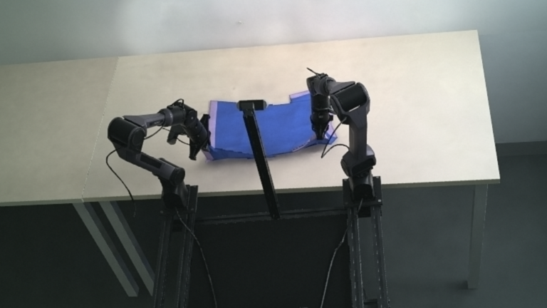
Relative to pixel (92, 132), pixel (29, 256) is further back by 0.63 m.
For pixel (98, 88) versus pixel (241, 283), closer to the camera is pixel (241, 283).
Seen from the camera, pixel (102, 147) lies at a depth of 2.83 m.
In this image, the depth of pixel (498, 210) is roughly 3.28 m.
